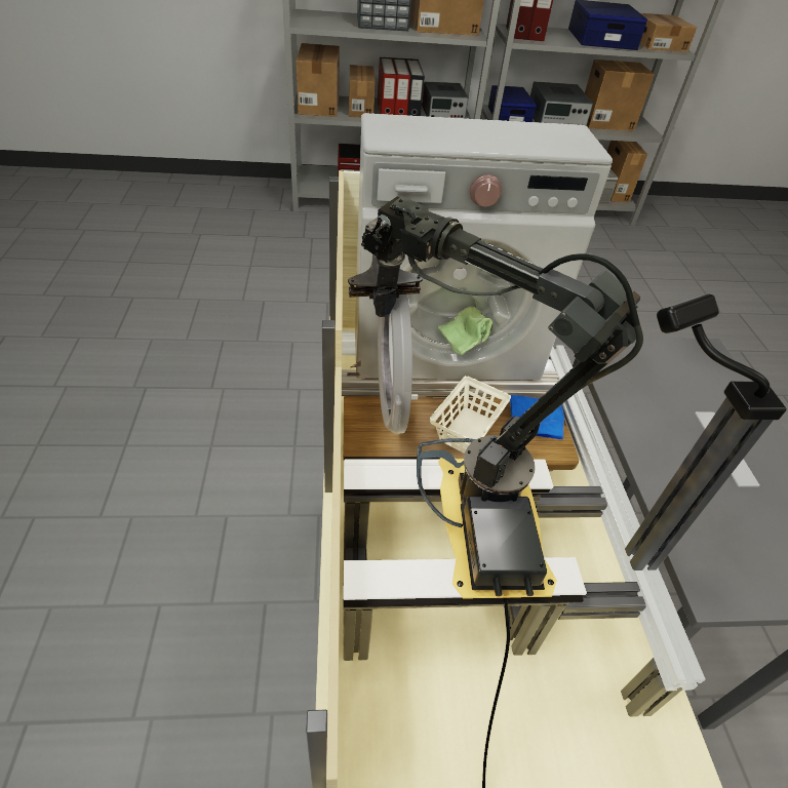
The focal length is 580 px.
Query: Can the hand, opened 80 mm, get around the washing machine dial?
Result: Yes
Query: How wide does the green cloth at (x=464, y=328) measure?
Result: Around 83 mm
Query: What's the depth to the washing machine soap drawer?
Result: Around 877 mm
